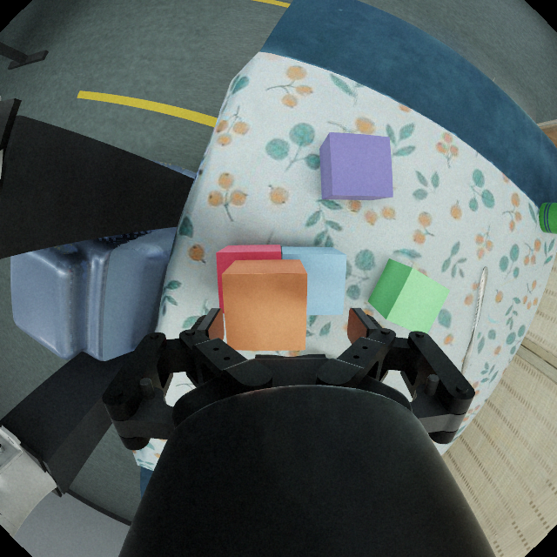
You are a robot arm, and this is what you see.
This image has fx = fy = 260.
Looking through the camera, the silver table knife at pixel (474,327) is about 37 cm away.
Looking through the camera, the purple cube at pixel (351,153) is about 25 cm away.
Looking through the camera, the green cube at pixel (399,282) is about 29 cm away.
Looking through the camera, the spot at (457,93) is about 28 cm away.
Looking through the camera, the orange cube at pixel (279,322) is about 21 cm away.
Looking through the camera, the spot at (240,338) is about 22 cm away.
